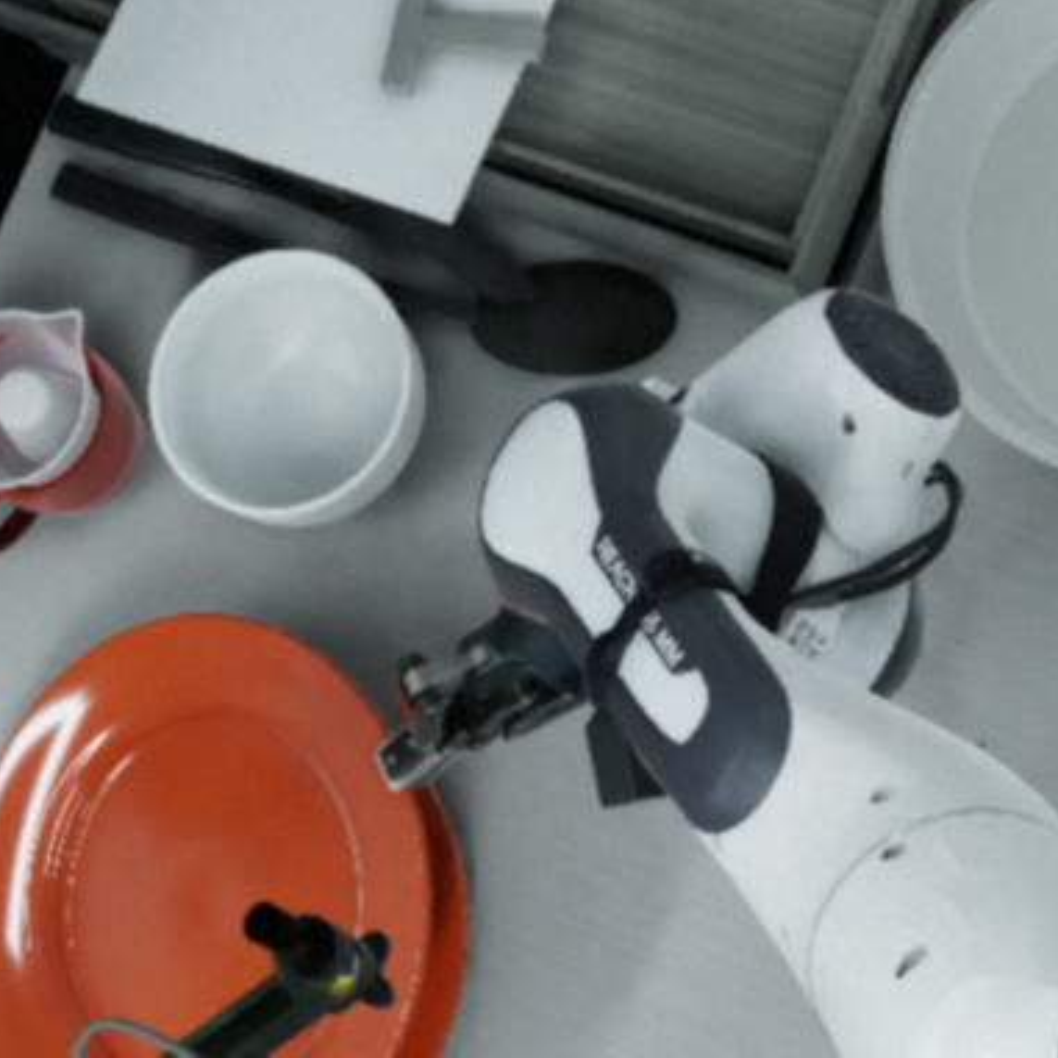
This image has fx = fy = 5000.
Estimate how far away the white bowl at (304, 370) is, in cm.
238.2
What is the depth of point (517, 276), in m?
2.375
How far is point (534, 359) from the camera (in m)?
2.376
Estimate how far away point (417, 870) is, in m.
2.196
